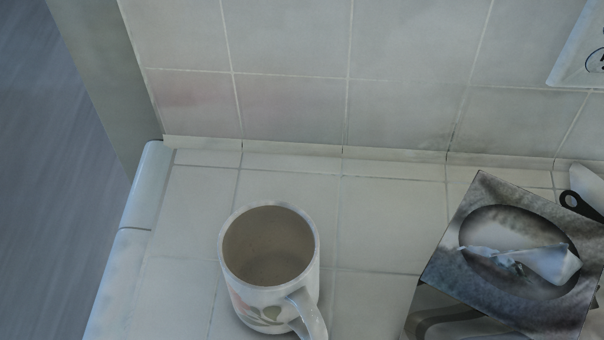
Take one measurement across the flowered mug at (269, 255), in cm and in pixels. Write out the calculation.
Real span ≈ 12.3 cm
Endpoints: (264, 199), (276, 334)
Span in pixels = sqrt((276 - 264)^2 + (334 - 199)^2) = 136 px
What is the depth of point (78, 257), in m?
1.609
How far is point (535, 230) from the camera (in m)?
0.448
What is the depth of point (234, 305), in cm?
52.3
